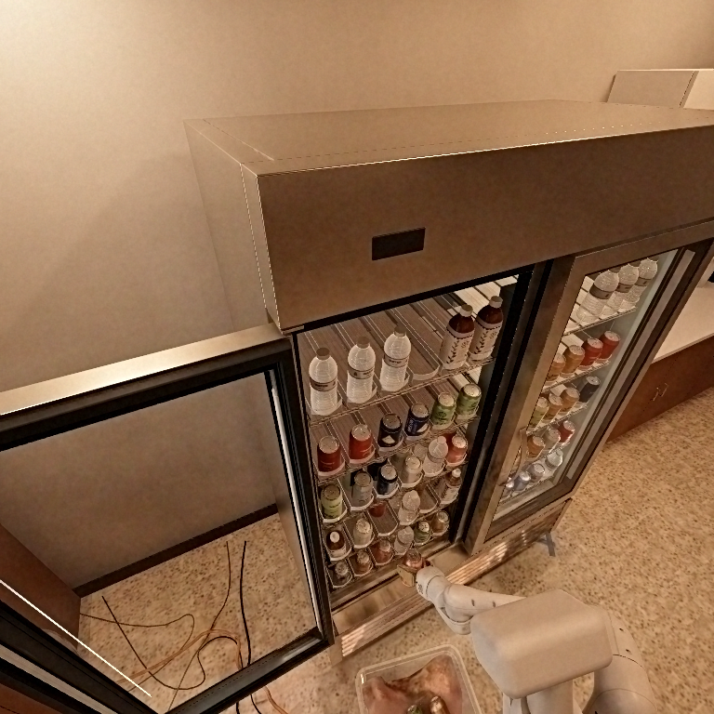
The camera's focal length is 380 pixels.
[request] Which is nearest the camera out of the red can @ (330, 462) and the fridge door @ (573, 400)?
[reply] That would be the red can.
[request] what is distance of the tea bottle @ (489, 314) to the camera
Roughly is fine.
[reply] It's 39 inches away.
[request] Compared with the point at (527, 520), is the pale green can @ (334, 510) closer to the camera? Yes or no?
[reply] Yes.
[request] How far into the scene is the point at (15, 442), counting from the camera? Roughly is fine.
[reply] The camera is 20 inches from the point at (15, 442).
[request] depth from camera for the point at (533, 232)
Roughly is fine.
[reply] It's roughly 30 inches from the lens.
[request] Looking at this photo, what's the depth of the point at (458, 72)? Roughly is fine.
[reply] Maybe 56 inches.
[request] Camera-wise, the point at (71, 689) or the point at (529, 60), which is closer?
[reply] The point at (71, 689) is in front.
